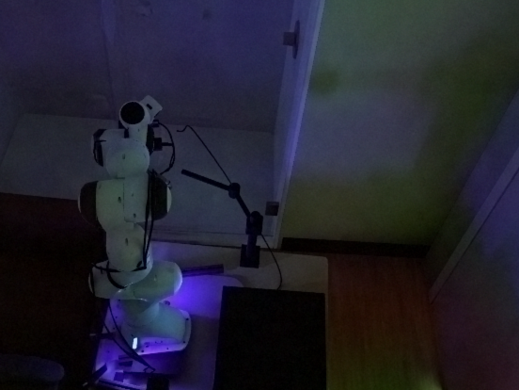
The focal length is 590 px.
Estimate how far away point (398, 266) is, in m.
3.19
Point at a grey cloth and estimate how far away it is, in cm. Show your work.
Pixel: (11, 369)
Edge pixels: (31, 382), (32, 356)
Apparent size = sqrt((32 - 31)^2 + (382 - 356)^2) = 26 px
Real size: about 8.2 cm
Depth = focal length * real size / apparent size = 590 * 8.2 / 26 = 186.1 cm
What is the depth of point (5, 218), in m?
2.25
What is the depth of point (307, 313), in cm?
201.7
